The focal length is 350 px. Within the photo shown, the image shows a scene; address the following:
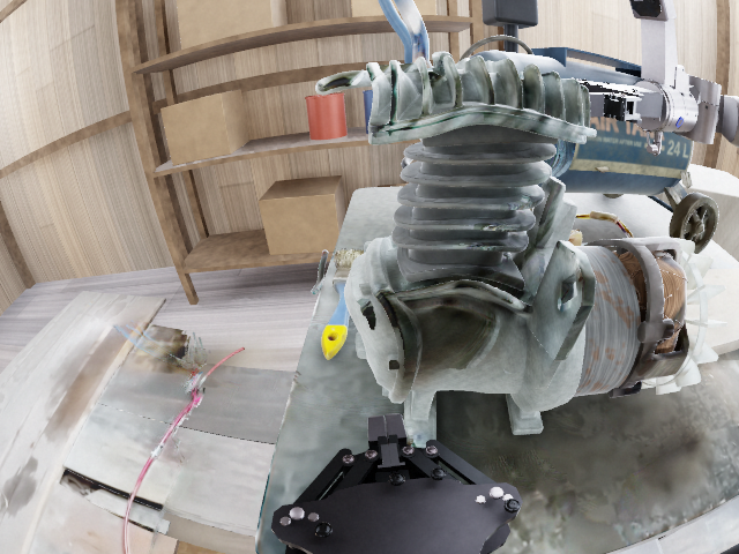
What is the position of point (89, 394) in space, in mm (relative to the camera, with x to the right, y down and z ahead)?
(-1226, 513, 1109)

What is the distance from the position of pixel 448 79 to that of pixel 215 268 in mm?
1593

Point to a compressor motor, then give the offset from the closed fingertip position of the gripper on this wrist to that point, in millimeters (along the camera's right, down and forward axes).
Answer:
[486, 315], offset (59, -51, 19)

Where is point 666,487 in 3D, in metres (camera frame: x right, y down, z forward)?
(0.235, 0.167, 0.165)

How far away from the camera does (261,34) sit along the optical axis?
1.001 m

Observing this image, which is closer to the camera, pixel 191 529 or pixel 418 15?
pixel 418 15

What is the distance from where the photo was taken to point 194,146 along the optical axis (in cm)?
126.1

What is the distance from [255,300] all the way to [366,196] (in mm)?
1124

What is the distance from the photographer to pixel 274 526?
3.79 inches

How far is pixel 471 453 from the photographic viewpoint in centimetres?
23.3

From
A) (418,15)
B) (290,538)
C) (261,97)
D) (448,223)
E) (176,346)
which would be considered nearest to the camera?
(290,538)

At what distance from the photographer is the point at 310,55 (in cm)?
142.1

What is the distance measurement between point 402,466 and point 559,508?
15.7 cm

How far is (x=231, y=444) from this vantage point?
0.973 m

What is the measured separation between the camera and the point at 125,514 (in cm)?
72.4

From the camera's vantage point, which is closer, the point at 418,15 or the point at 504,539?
the point at 504,539

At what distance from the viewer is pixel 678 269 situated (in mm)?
175

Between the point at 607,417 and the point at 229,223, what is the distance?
1.995 meters
